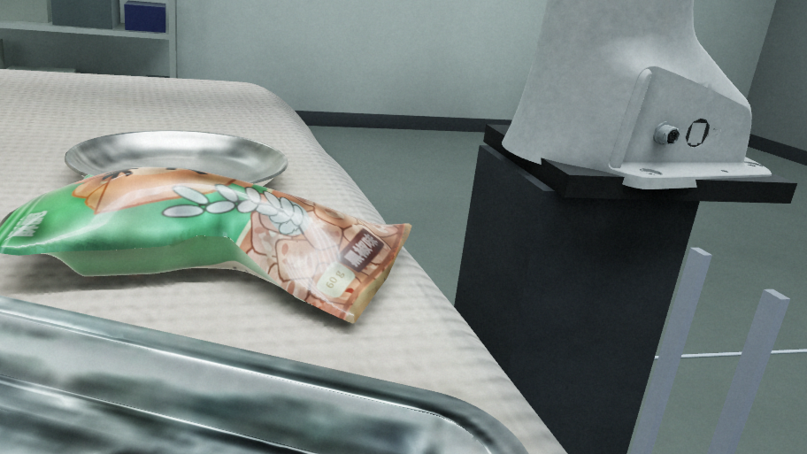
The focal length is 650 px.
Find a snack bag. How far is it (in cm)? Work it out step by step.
Location: (347, 252)
Edge pixels: (25, 203), (391, 267)
Apparent span = sqrt((391 - 25)^2 + (267 - 203)^2) = 372 px
True span: about 16.4 cm
Distance from the camera = focal length * true span / apparent span = 650 * 16.4 / 372 = 28.7 cm
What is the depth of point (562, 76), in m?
0.512
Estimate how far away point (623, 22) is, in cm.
48.2
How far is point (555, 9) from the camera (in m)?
0.515
